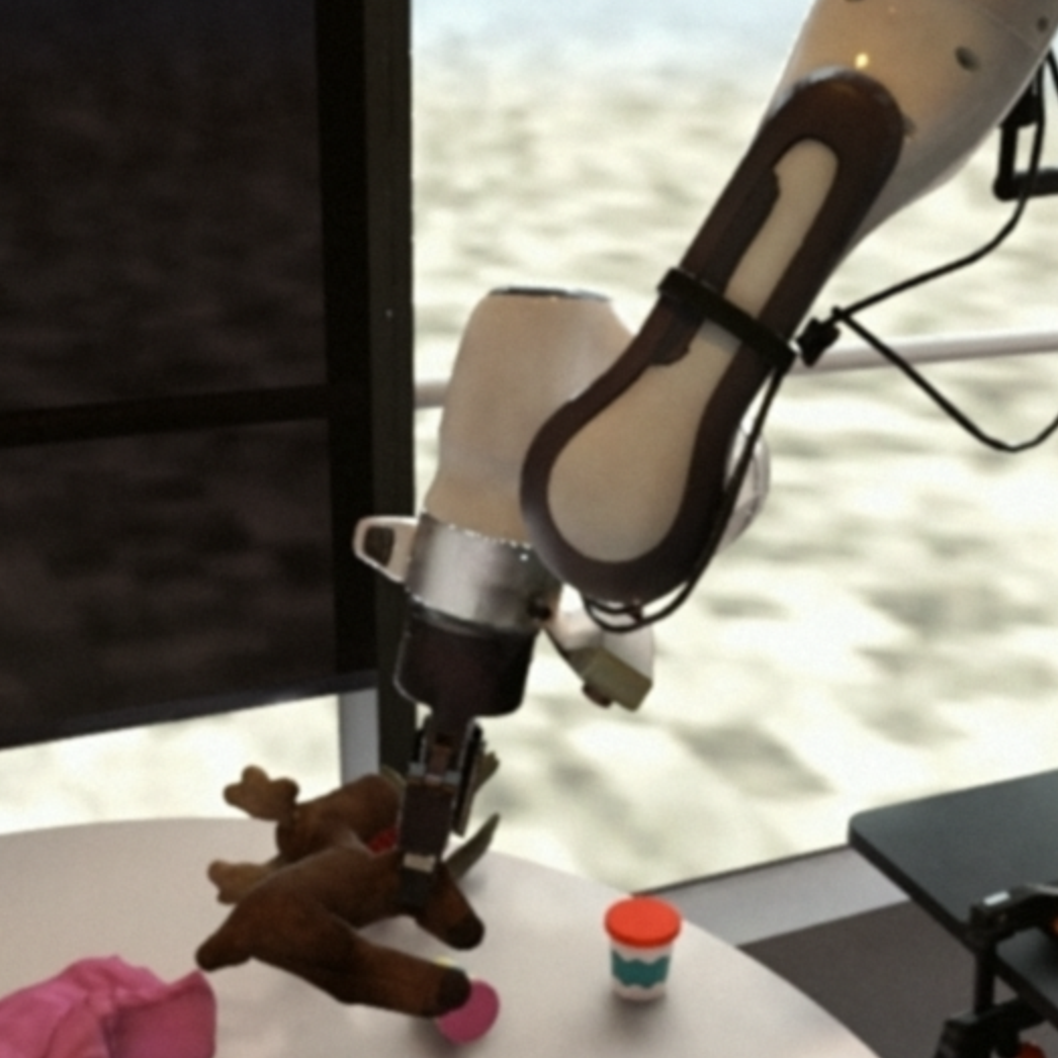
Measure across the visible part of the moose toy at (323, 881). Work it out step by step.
Actual size ≈ 16.1 cm
Edge pixels: (214, 860), (475, 911)
Size in pixels = √((475 − 214)² + (911 − 860)²) = 266 px
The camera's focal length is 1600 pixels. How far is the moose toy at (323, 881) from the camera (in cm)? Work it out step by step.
Distance = focal length × actual size / size in pixels = 1600 × 16.1 / 266 = 96.8 cm
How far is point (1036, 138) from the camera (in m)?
0.82
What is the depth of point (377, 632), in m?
1.98
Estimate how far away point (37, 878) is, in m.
1.18
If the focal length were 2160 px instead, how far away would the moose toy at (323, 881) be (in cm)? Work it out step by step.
Distance = focal length × actual size / size in pixels = 2160 × 16.1 / 266 = 130.7 cm
